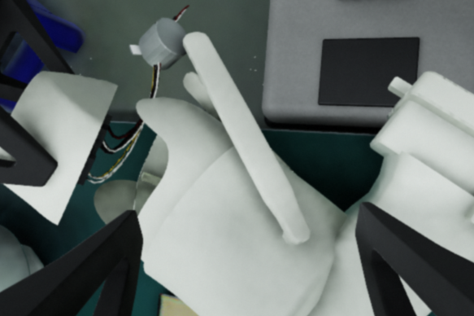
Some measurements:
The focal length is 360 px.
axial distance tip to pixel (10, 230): 14.3 centimetres.
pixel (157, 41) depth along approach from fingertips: 11.8 centimetres.
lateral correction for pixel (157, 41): Left.
